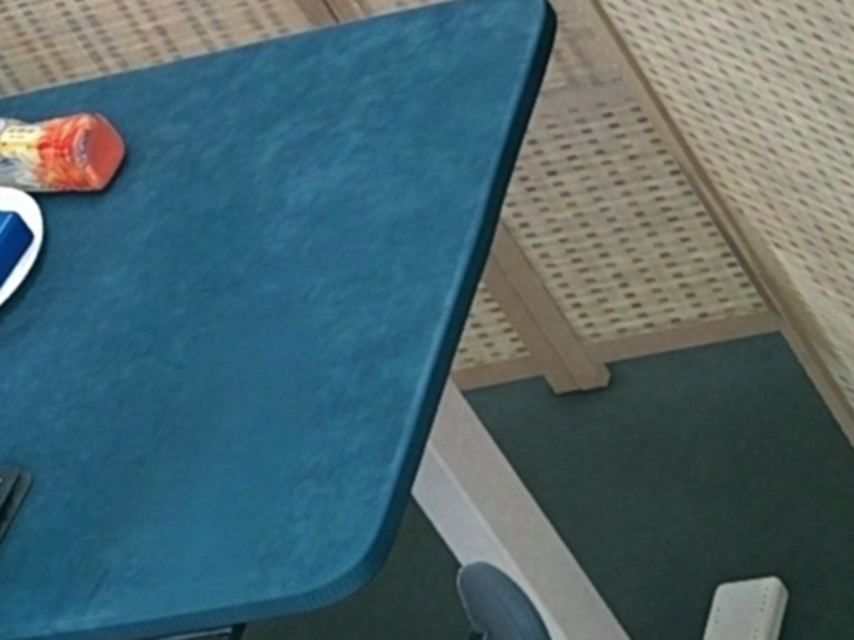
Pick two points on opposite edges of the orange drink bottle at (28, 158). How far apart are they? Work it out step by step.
True span ≈ 6.2 cm
Edge pixels: (27, 124), (29, 191)
Apparent span = √((29 − 27)² + (191 − 124)²) = 67 px
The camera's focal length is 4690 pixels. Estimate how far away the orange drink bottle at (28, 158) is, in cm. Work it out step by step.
Distance = focal length × true span ÷ apparent span = 4690 × 6.2 ÷ 67 = 434.0 cm
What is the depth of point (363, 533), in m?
3.71
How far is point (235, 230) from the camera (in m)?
4.11
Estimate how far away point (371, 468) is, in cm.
376.8
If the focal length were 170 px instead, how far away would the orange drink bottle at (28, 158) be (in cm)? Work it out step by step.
Distance = focal length × true span ÷ apparent span = 170 × 6.2 ÷ 67 = 15.7 cm
